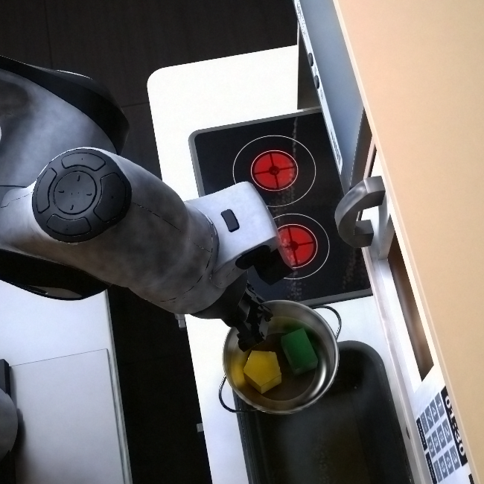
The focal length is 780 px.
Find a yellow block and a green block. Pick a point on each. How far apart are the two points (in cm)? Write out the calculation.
Yellow block: pixel (267, 374), depth ≈ 82.1 cm
Green block: pixel (301, 348), depth ≈ 83.2 cm
Gap across the image ≈ 4.5 cm
Depth gap = 83.2 - 82.1 = 1.1 cm
Straight-line distance = √(gap across the image² + depth gap²) = √(4.5² + 1.1²) = 4.6 cm
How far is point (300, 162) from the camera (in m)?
1.020
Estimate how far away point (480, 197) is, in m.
0.543
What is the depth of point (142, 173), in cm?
55.5
